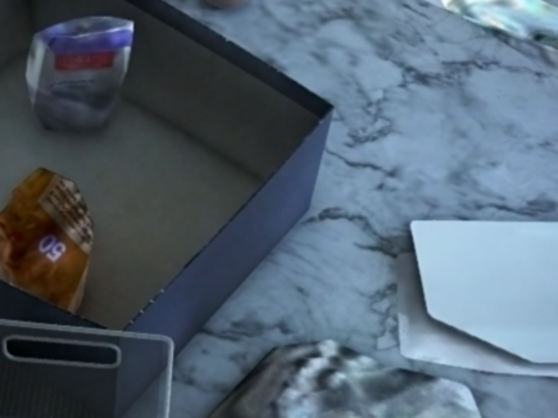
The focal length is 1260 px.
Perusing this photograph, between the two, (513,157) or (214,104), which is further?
(513,157)

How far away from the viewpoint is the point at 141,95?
1095 mm

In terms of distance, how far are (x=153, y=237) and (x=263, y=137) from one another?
0.401 feet

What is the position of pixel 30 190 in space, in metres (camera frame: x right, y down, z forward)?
(-0.188, -0.014, 0.950)

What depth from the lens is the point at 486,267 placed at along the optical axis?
1.035 meters

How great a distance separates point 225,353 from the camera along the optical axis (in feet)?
3.160

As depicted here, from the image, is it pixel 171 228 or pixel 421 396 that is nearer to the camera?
pixel 421 396

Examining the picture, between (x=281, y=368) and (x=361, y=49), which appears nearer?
(x=281, y=368)

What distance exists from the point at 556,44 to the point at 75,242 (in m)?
1.378

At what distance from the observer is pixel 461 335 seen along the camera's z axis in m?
1.003

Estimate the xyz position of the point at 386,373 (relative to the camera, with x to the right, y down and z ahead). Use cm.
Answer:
(8.1, 12.5, 96.0)

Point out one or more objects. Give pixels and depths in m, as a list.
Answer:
- purple pouch [63, 83]: 1.016 m
- white papers [539, 328]: 1.008 m

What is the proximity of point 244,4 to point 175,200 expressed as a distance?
257 mm

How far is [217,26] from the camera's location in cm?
118.8

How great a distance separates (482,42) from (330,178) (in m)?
0.243

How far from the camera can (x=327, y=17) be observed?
1.216 metres

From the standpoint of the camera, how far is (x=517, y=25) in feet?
7.055

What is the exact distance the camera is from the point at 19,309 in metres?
0.856
